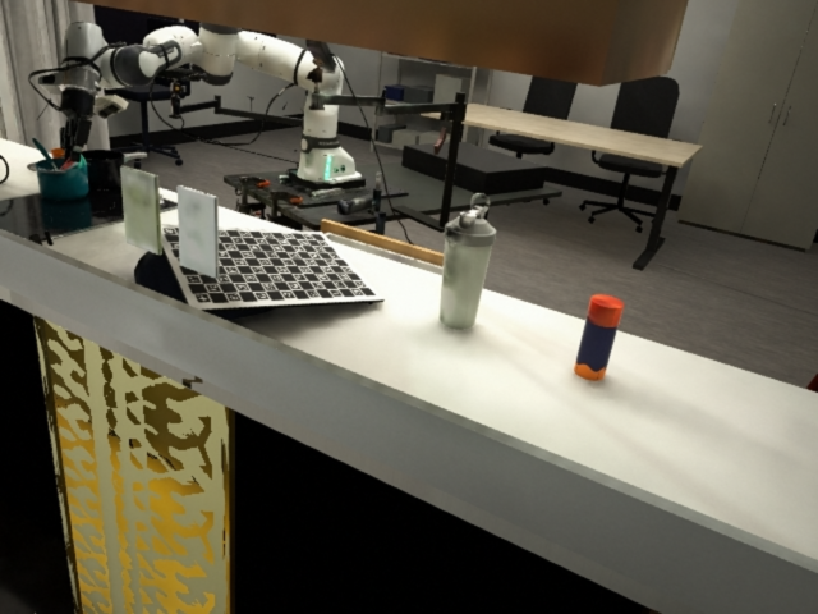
Q: Longest visible extent of the orange navy cylindrical container?
[A] 14.4 cm [B] 9.3 cm
A: A
Q: Teleop here, how wide is the grey shaker bottle so I can set the jaws?
[A] 16.1 cm [B] 7.8 cm
A: B
Q: Exceeds 6.4 cm in width: the orange navy cylindrical container?
[A] No [B] Yes
A: A
Q: Please tell me how long the grey shaker bottle is.
[A] 46.8 cm [B] 12.4 cm [C] 91.2 cm [D] 24.1 cm
A: D
